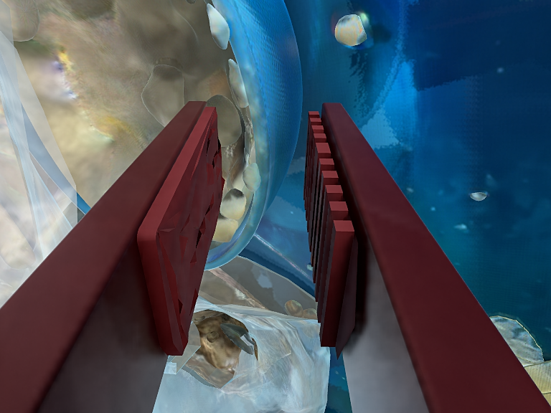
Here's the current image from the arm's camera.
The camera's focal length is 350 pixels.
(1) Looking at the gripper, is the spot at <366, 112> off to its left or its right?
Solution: right
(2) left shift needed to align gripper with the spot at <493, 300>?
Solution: nope
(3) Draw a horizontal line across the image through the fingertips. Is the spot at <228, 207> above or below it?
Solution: below
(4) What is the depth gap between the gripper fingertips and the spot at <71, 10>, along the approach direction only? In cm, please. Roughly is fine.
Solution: around 5 centimeters
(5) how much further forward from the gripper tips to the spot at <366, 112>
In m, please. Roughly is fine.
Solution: around 0.04 meters
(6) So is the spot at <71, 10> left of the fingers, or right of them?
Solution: left
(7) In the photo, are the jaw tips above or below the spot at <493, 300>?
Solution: above
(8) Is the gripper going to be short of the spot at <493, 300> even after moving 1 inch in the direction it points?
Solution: nope
